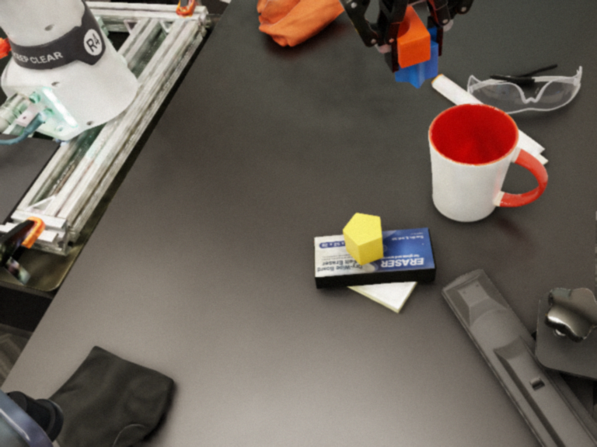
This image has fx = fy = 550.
(1) Distance of the eraser box seen at (398,254) from the lens, in millimetres? Return JSON.
Solution: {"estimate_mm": 585}
(2) Does the spot at pixel (400,436) appear closer to the camera than the clear safety glasses seen at (511,101) in this picture? Return JSON.
Solution: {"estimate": true}
(3) How far is the white mug seen at (465,143) located from the eraser box seen at (398,254), in millimetres? Return JSON.
Solution: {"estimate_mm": 158}
(4) From the camera's point of view, which is nearer: the long white strip seen at (462,98) or the white mug seen at (465,143)? Return JSON.
Solution: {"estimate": "white mug"}
